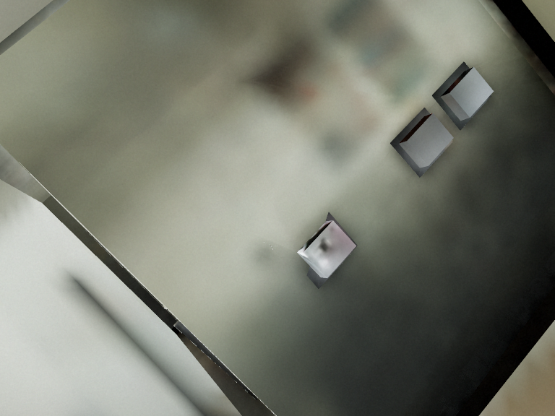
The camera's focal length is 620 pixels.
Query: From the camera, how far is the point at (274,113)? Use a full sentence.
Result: From the look of it, the point at (274,113) is 283 centimetres from the camera.
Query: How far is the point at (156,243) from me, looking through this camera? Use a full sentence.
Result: The picture puts the point at (156,243) at a depth of 262 centimetres.
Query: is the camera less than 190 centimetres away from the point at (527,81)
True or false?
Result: false
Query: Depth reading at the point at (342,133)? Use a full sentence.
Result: The distance from the camera to the point at (342,133) is 293 centimetres.
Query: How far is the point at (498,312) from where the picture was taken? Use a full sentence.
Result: The point at (498,312) has a depth from the camera of 313 centimetres.
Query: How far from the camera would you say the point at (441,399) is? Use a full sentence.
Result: The point at (441,399) has a depth from the camera of 300 centimetres.
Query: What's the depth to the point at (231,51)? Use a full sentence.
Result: Seen from the camera, the point at (231,51) lies at a depth of 279 centimetres.
